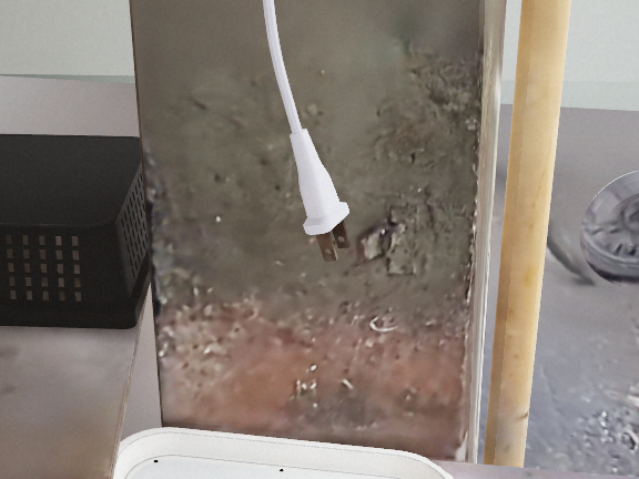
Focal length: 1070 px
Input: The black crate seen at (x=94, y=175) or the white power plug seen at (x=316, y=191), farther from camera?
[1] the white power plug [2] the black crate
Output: [2] the black crate
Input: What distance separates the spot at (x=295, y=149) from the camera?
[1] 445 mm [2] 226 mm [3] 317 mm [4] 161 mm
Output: [1] 445 mm
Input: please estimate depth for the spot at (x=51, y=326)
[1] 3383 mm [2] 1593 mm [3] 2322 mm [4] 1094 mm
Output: [4] 1094 mm
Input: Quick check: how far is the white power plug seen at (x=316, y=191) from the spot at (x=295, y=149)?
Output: 20 mm
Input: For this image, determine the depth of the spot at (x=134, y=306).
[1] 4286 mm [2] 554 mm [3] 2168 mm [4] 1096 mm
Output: [4] 1096 mm
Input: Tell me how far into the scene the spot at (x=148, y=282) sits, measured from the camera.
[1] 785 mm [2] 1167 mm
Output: [2] 1167 mm
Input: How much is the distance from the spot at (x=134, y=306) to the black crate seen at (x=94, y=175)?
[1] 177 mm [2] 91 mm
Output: [1] 177 mm
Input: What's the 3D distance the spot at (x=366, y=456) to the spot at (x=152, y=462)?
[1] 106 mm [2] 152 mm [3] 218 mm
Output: [3] 218 mm
